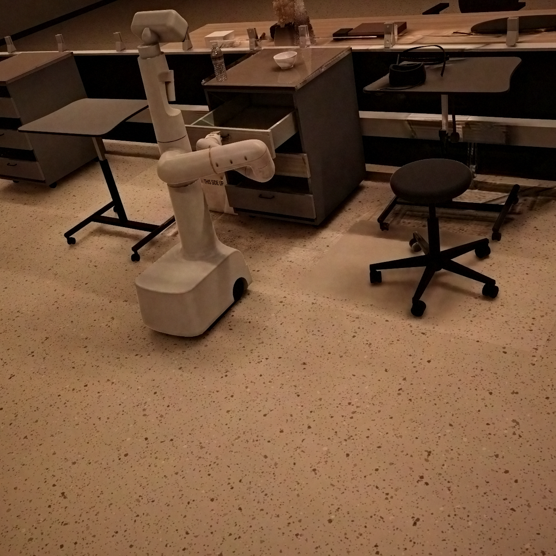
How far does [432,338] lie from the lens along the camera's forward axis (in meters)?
2.903

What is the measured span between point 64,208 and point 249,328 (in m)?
2.243

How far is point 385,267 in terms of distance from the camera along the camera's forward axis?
10.730 ft

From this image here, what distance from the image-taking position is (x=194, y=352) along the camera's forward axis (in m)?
3.121

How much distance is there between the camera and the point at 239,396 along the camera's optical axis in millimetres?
2816

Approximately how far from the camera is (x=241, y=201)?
3.972 meters

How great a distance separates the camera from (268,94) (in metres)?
3.861

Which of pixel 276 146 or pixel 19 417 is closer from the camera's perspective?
pixel 19 417

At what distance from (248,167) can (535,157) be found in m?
1.725

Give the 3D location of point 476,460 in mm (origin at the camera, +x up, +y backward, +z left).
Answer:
(-635, -2328, -692)

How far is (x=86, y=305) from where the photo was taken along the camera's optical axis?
11.947ft

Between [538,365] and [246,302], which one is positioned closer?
[538,365]

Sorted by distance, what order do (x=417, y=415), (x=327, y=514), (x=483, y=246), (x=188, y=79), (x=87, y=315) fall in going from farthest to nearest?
1. (x=188, y=79)
2. (x=87, y=315)
3. (x=483, y=246)
4. (x=417, y=415)
5. (x=327, y=514)

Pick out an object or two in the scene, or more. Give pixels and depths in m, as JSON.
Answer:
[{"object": "rolling stool", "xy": [435, 184], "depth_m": 2.873}, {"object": "headset", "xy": [395, 77], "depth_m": 3.289}, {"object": "clear water bottle", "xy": [218, 54], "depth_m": 3.567}]

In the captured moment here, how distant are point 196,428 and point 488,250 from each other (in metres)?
1.687

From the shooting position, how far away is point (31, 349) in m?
3.378

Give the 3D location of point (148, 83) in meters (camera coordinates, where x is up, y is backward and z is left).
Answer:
(0.828, -2.838, 0.551)

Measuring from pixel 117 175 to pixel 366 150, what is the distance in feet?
6.561
